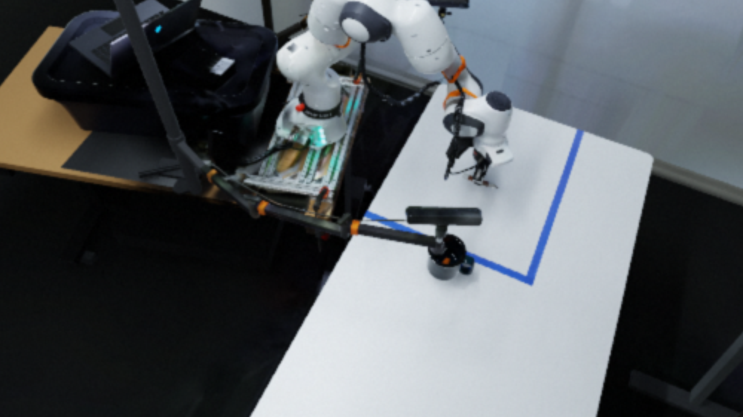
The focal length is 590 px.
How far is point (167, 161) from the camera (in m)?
1.827
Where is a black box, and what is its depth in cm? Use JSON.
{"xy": [207, 64], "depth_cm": 174.3}
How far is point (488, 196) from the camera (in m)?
1.816
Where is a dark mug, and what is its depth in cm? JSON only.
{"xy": [443, 273], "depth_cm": 159.7}
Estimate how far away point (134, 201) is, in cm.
234.5
